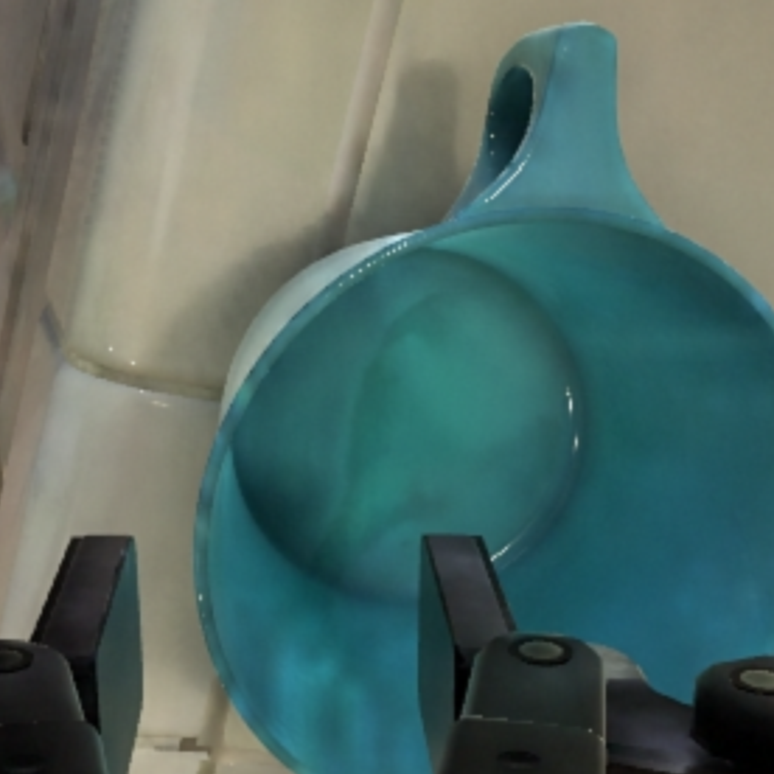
Along the tool axis, the spot at <357, 618> sits beyond the tool tip by 4 inches.
The approach depth from the fingertips to the spot at <548, 427> is about 4 inches.
The spot at <769, 587> appears at a camera distance of 10 inches.
Lining my fingers up with the spot at <548, 427> takes a sideways move of 2 inches to the right.
